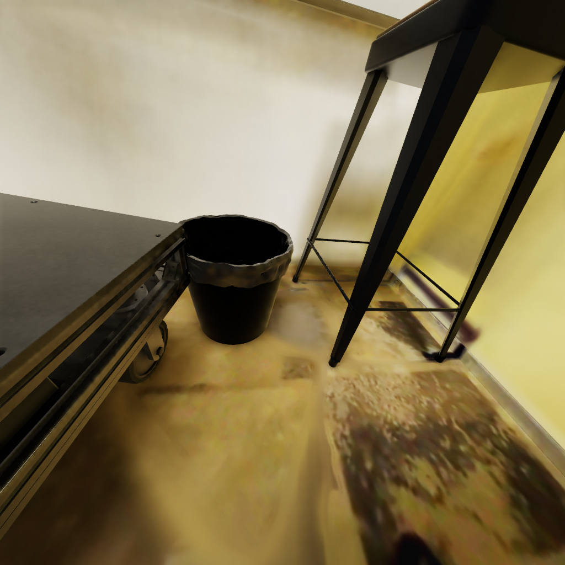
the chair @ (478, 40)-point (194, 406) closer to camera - the chair @ (478, 40)
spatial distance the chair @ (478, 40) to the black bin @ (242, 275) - 49.1 centimetres
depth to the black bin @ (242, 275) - 44.6 centimetres
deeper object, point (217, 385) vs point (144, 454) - point (217, 385)
